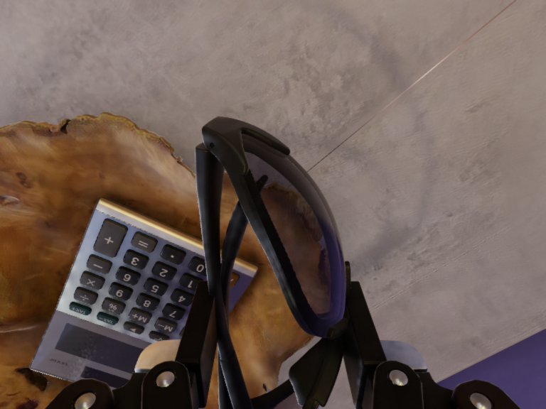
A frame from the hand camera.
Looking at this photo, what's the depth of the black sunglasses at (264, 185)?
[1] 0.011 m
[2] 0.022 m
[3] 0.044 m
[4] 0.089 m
[4]
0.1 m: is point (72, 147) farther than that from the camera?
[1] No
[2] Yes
[2]
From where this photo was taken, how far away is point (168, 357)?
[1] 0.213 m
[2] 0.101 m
[2]
